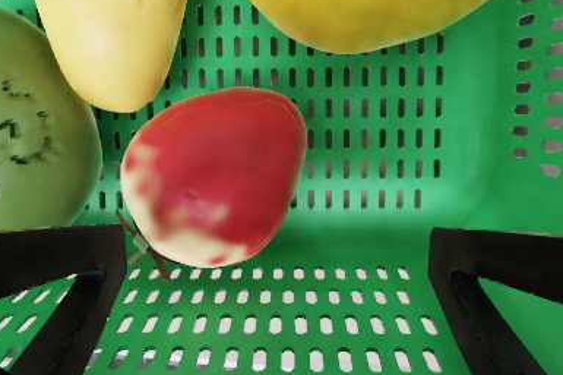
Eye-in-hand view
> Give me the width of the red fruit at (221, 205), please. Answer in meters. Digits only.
0.053
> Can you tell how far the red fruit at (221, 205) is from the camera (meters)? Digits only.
0.098
